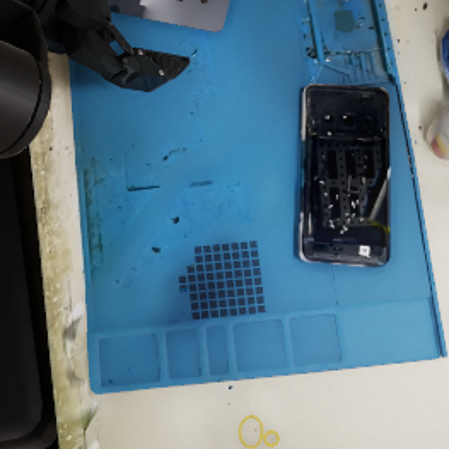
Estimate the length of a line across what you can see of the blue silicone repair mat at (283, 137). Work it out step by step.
Actual size: about 29.4 cm
Edges: (75, 159), (407, 125)
Apparent size = sqrt((407 - 75)^2 + (159 - 125)^2) = 334 px
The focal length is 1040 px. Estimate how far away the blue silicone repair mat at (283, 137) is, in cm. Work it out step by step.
Distance from the camera = focal length * actual size / apparent size = 1040 * 29.4 / 334 = 91.5 cm
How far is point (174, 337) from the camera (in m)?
0.86
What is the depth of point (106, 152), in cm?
91.3
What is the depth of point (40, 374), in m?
1.33
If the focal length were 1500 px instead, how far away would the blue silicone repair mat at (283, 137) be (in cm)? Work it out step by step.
Distance from the camera = focal length * actual size / apparent size = 1500 * 29.4 / 334 = 132.0 cm
